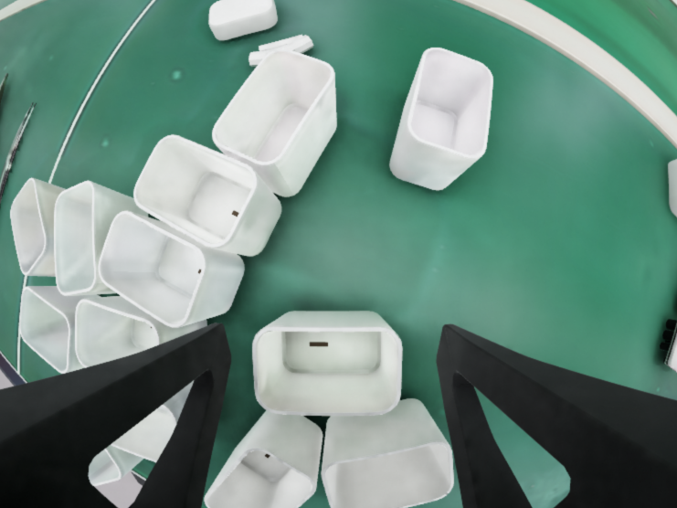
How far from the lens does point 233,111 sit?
3.82 inches

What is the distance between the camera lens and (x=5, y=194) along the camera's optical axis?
14.0cm

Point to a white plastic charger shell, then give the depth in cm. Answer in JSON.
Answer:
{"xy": [369, 475], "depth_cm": 10.7}

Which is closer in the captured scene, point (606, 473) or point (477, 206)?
point (606, 473)

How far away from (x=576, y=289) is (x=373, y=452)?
13.3 centimetres

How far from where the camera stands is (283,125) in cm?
13.5

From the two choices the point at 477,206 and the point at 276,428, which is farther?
the point at 477,206

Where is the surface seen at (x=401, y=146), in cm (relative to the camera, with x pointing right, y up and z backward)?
(2.3, 3.9, -10.6)

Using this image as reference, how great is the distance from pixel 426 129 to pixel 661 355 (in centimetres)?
23.4

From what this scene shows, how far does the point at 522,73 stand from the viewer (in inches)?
5.47

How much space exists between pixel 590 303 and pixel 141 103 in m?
0.28

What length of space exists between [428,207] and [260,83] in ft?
0.29

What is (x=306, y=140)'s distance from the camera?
0.340 ft

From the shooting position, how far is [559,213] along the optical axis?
133 millimetres

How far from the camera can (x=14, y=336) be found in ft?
0.43

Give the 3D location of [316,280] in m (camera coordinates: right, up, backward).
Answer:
(-0.009, -0.012, -0.132)

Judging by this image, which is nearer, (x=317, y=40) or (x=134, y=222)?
(x=134, y=222)

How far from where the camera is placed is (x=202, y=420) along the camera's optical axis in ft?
0.21
